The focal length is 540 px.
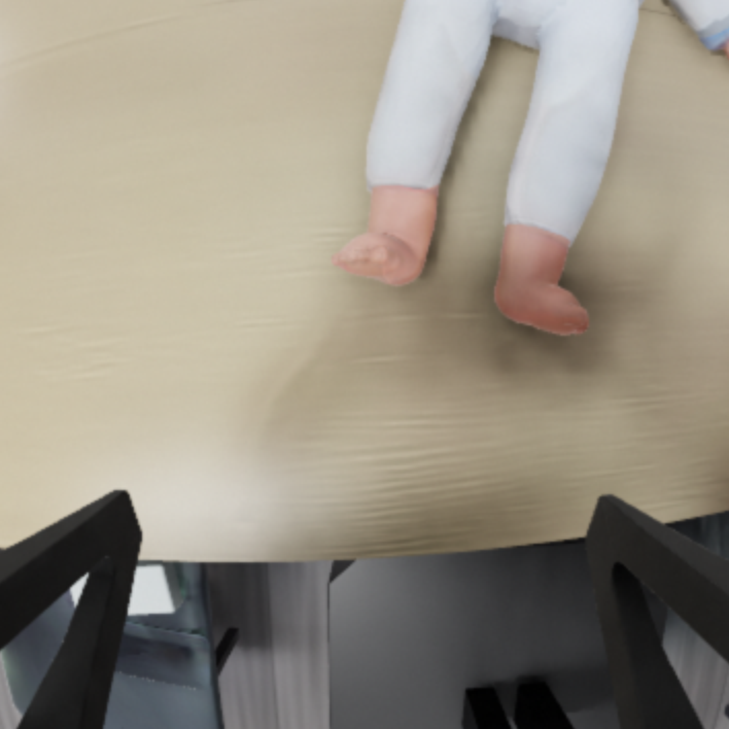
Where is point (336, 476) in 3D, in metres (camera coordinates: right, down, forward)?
(-0.017, 0.070, 0.332)

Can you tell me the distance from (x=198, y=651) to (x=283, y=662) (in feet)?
1.527

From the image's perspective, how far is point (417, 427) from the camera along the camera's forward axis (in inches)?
13.10

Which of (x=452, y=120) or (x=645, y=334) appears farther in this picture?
(x=645, y=334)

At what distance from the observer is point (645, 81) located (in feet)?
1.128

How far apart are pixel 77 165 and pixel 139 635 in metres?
0.614

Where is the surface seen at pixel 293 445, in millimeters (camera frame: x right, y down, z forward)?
(-44, 51, 333)

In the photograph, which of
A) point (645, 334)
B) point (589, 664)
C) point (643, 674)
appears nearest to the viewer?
point (643, 674)

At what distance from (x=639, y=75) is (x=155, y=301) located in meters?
0.398

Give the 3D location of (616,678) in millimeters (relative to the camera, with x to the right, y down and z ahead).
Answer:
(50, 62, 87)

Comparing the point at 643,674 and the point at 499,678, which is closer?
the point at 643,674

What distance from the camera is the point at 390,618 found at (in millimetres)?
806

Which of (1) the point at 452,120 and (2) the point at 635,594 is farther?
(1) the point at 452,120

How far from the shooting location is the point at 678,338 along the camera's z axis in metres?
0.334

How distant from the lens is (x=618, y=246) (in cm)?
33.7

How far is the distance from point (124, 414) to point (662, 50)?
497 mm

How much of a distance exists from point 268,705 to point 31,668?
56.6 centimetres

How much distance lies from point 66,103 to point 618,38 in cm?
40.2

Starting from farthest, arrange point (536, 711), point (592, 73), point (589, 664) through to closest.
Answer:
point (589, 664) > point (536, 711) > point (592, 73)

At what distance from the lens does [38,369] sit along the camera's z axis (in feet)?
1.105

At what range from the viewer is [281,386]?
0.335m

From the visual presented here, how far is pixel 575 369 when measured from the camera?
0.334m

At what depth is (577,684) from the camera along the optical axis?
2.610 feet
